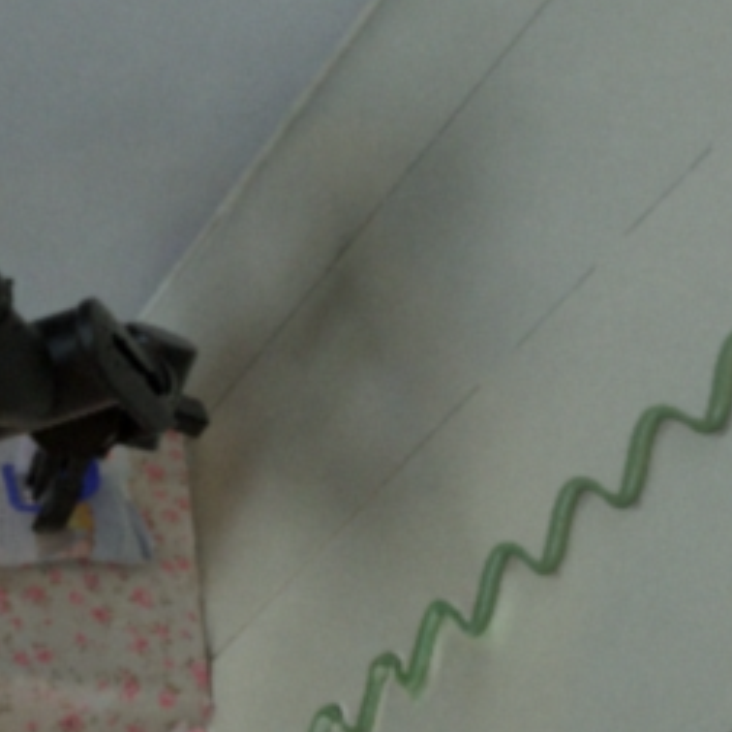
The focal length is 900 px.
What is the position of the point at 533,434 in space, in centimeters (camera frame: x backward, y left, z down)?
(-84.4, -16.0, 6.6)

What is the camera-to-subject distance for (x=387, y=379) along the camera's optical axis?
3.559ft

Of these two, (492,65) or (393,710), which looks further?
(492,65)

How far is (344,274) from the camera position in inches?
49.83

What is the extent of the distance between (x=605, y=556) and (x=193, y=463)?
0.842 meters

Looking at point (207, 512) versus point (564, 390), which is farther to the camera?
point (207, 512)

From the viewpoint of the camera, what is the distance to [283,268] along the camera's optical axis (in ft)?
4.681

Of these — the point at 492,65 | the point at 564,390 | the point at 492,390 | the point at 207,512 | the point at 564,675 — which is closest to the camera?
the point at 564,675

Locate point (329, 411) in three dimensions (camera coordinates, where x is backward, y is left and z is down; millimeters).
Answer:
(-1163, 44, 59)

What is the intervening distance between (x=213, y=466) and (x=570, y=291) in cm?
67.9

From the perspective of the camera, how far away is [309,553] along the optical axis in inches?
42.47

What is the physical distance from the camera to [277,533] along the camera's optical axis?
115.3 centimetres

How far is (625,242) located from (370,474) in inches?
15.56

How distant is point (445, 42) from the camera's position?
4.204 ft

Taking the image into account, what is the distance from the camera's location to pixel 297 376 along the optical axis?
4.144 ft

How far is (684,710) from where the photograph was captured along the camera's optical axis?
0.608 metres

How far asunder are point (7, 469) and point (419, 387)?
0.522 meters

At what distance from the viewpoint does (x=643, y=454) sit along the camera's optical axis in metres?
0.709

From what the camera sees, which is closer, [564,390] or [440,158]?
[564,390]

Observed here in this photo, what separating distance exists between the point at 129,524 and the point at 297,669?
0.315 m

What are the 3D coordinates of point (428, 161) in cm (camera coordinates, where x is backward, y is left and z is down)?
(-119.9, -8.5, -26.7)

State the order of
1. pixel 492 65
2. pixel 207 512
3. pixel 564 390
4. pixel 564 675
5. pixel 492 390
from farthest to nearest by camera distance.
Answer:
pixel 207 512
pixel 492 65
pixel 492 390
pixel 564 390
pixel 564 675
